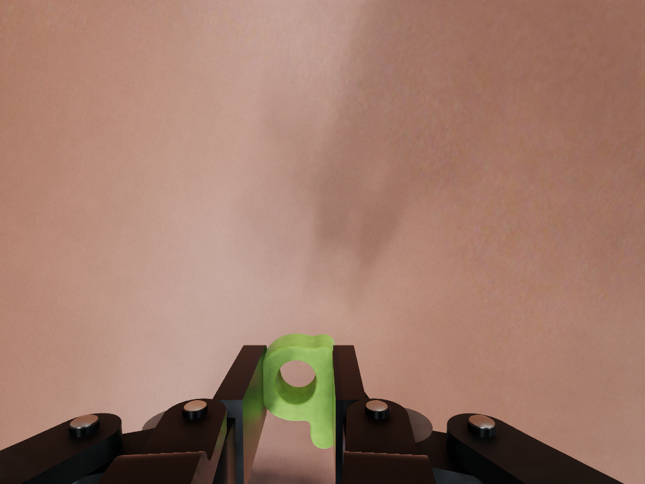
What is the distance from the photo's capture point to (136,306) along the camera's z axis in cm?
19.8

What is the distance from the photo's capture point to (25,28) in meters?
0.183

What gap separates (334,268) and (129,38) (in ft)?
0.472

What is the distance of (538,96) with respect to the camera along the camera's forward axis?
0.629ft

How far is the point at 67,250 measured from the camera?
19.4cm

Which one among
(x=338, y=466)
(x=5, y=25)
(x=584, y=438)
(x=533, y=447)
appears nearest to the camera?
(x=533, y=447)

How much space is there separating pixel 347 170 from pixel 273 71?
58 millimetres

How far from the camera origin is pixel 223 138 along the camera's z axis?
0.190 m

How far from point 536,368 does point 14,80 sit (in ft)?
0.955

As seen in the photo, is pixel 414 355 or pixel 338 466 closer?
pixel 338 466

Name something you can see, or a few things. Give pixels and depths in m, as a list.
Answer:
- green letter (319, 355): 0.115 m

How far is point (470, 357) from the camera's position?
0.673 ft

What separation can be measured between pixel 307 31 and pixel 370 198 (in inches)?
3.27

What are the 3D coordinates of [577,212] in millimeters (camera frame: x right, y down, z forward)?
(127, -15, 198)

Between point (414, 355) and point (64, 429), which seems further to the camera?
point (414, 355)

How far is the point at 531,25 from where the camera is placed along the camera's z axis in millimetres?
188

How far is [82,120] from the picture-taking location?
0.188 meters

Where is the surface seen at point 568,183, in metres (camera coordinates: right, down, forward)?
(0.121, -0.029, 0.197)
